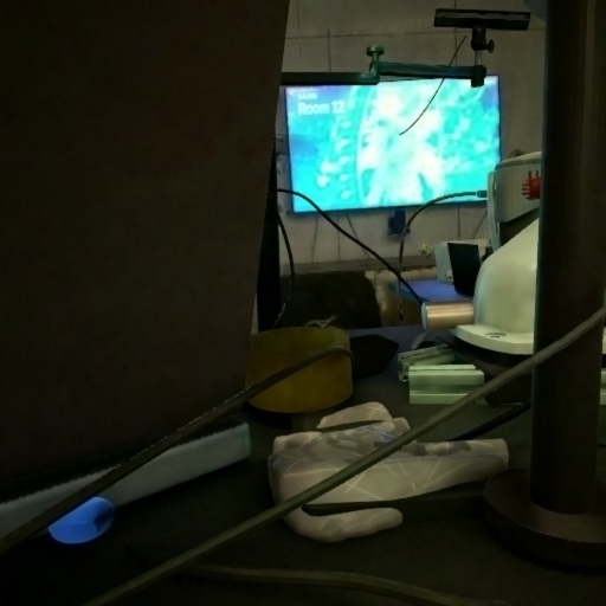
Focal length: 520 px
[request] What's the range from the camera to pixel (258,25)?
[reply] 10.0in
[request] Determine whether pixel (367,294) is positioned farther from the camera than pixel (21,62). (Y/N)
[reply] Y
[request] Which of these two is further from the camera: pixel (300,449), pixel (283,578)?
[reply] pixel (300,449)
